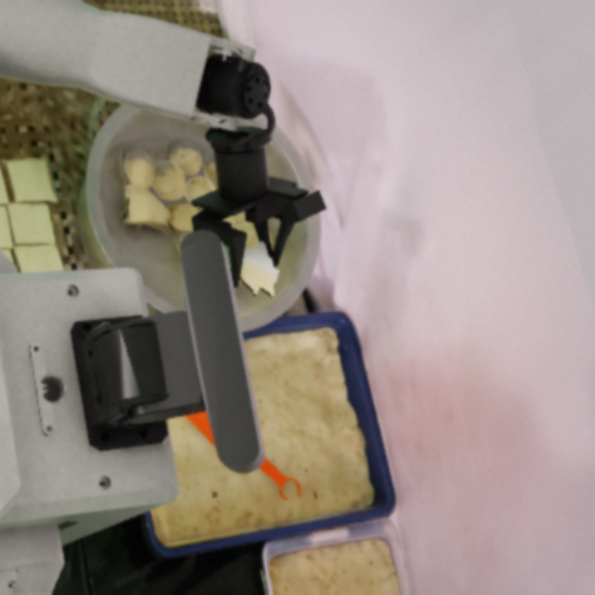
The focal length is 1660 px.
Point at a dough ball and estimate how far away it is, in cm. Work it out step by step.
Location: (171, 183)
Endpoints: (169, 160), (169, 200)
Apparent size = 200 - 160 = 40 px
Real size ~ 5.2 cm
Distance from the camera = focal length * real size / apparent size = 1660 * 5.2 / 40 = 215.8 cm
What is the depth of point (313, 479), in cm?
214.0
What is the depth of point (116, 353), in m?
1.186
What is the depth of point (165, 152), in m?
2.170
